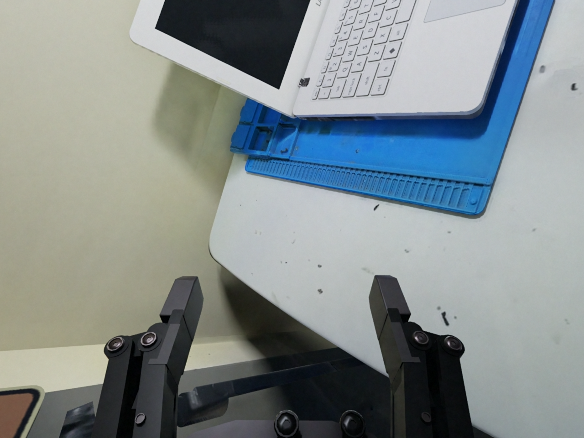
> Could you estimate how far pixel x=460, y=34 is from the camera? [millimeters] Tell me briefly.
Measured from the camera, pixel x=460, y=34 is 240 millimeters away.
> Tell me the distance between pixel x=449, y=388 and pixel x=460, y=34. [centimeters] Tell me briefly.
distance from pixel x=449, y=388 to pixel x=460, y=34 is roughly 26.8 centimeters
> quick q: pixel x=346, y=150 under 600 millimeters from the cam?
Yes.
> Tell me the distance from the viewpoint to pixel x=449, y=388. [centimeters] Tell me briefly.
From the lens, pixel x=449, y=388 is about 8.3 centimeters away.
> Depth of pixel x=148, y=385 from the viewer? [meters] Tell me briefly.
Pixel x=148, y=385 lies at roughly 0.084 meters from the camera.
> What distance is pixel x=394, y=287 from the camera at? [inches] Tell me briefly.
From the lens, pixel x=394, y=287 is about 4.4 inches away.
